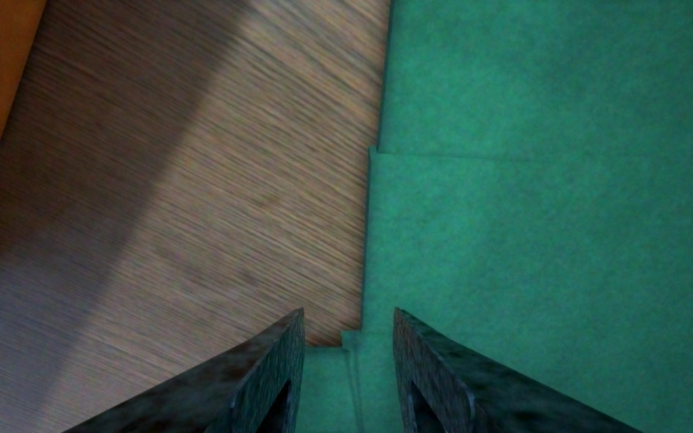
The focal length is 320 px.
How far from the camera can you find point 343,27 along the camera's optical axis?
0.347 feet

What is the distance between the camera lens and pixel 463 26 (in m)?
0.101

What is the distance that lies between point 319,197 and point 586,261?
10.9 centimetres

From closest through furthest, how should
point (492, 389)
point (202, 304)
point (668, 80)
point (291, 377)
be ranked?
point (492, 389)
point (291, 377)
point (668, 80)
point (202, 304)

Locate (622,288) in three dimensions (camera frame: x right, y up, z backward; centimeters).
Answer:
(11.4, -3.0, -13.0)

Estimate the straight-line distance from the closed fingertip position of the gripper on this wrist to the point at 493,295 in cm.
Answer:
6.5

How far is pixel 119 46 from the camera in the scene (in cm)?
10.9

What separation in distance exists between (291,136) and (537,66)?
0.284ft

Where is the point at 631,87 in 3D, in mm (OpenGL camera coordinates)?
(95, 43, -106)

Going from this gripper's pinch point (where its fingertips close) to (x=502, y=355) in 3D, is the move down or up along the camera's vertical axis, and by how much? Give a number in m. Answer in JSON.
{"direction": "down", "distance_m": 0.026}

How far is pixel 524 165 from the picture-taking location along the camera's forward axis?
0.377 ft

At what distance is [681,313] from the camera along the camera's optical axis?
13.4 cm

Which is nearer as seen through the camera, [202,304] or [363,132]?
[363,132]

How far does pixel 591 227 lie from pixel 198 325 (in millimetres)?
170

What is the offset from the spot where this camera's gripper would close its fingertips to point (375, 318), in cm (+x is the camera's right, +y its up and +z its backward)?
(1.2, -0.8, -3.0)

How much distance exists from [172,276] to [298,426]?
0.316 feet

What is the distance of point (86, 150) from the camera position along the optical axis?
120mm

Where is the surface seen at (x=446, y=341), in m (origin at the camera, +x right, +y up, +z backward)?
(0.022, -0.028, -0.070)

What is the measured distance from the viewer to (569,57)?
10.3 cm

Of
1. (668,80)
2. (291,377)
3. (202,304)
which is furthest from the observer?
(202,304)

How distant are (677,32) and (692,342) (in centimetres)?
12.8

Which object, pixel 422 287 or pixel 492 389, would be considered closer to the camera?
pixel 492 389

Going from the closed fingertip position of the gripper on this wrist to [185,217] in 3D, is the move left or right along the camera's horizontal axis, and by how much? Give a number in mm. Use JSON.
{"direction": "left", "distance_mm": 66}

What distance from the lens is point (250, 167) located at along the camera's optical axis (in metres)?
0.121

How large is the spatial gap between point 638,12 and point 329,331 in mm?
160

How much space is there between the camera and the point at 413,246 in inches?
4.94

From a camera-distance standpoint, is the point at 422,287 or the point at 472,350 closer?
the point at 472,350
